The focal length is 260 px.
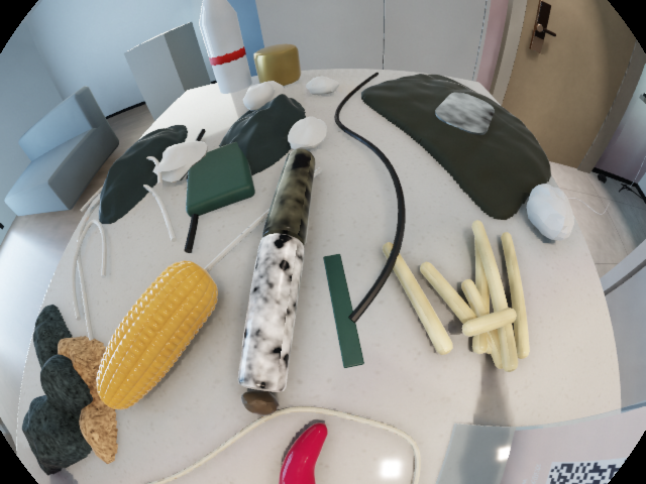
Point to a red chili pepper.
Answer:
(306, 456)

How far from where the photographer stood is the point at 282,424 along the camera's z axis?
0.384ft

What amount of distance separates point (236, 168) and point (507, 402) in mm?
274

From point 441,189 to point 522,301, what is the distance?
0.379 feet

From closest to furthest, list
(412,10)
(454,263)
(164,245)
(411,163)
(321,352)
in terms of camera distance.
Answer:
(321,352) < (454,263) < (164,245) < (411,163) < (412,10)

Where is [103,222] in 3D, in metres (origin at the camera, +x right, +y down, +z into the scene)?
(-0.252, -0.023, 0.220)

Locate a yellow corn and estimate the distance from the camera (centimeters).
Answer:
[120,386], 9.8 centimeters

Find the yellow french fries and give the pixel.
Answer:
[494, 342]

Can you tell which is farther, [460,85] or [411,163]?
[460,85]

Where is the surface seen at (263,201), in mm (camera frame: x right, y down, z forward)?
(-49, -34, 210)

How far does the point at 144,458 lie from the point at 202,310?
4.77 inches

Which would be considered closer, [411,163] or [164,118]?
[411,163]

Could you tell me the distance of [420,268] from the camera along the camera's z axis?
15.8cm

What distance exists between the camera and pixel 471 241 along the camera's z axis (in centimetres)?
17.2

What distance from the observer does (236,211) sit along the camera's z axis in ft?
0.678

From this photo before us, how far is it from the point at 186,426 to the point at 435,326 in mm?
163

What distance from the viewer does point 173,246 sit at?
0.631 feet

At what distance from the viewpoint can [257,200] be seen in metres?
0.212

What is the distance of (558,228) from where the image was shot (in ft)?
0.470

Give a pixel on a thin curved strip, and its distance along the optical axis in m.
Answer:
(252, 425), 0.114 m

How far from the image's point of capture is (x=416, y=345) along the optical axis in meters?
0.136
